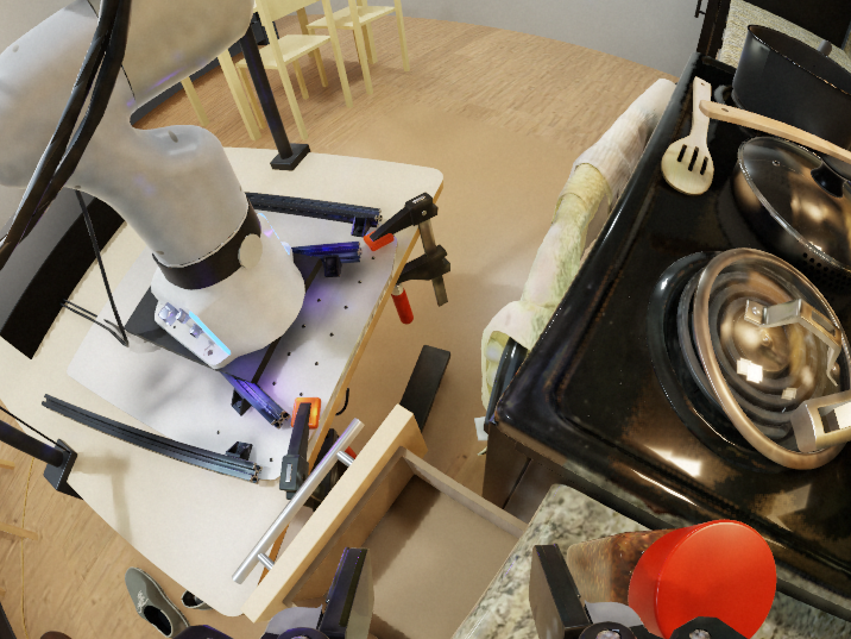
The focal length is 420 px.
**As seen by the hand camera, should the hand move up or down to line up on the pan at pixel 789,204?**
The gripper should go up.

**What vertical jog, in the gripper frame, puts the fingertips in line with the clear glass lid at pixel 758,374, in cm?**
The up/down offset of the clear glass lid at pixel 758,374 from the tool axis, in the gripper's own frame, is 3.6 centimetres up.

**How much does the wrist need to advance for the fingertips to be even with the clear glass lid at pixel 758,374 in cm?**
Estimated 10.8 centimetres.

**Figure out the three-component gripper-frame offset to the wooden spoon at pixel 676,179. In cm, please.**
Should be 22.3 centimetres right, 20.1 centimetres up and 24.6 centimetres forward.

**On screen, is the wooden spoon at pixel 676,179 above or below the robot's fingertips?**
The wooden spoon at pixel 676,179 appears above the robot's fingertips in the 2D image.

